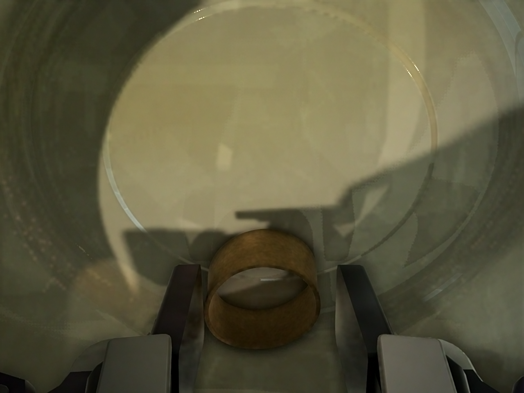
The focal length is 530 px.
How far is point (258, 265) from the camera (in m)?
0.119
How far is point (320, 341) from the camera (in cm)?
14.7
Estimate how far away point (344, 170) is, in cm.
11.8
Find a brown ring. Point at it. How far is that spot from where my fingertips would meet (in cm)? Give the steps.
Where the fingertips would meet: at (269, 297), depth ≈ 13.1 cm
Brown ring: at (289, 254), depth ≈ 12.4 cm
Ahead = object depth - fingertip depth = 12.4 - 13.1 = -0.7 cm
Right of the fingertips ≈ 0.5 cm
Down from the fingertips ≈ -1.2 cm
Distance = √(ahead² + right² + down²) = √((-0.7)² + 0.5² + (-1.2)²) = 1.5 cm
